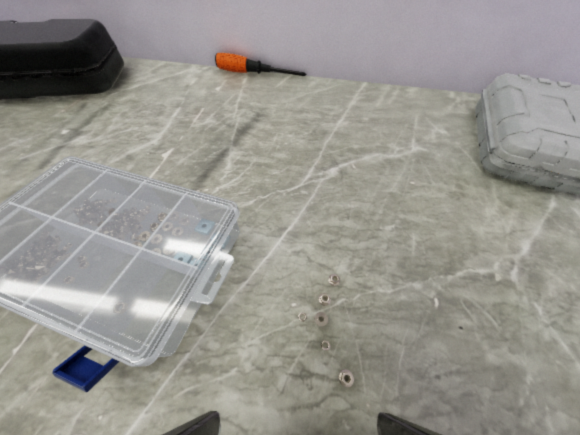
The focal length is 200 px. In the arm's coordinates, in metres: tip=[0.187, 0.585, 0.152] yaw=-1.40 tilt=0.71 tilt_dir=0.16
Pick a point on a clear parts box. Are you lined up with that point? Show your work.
Clear parts box: at (96, 241)
Where the gripper would land, going straight down: (293, 389)
Error right in the image ≈ -0.159 m
Error up in the image ≈ 0.101 m
Image right, in the arm's axes = (cos(yaw), sin(yaw)) = (cos(-1.40), sin(-1.40)) = (0.170, -0.985)
Image up, in the arm's axes = (-sin(yaw), cos(yaw)) = (0.985, 0.170)
Move = error right · image right + error up · image up = -0.159 · (0.170, -0.985) + 0.101 · (0.985, 0.170) = (0.072, 0.174) m
New position = tip + move = (0.187, 0.585) + (0.072, 0.174) = (0.259, 0.759) m
Length of the move = √(0.072² + 0.174²) = 0.188 m
Lined up (within 0.02 m)? 0.188 ≥ 0.02, so no
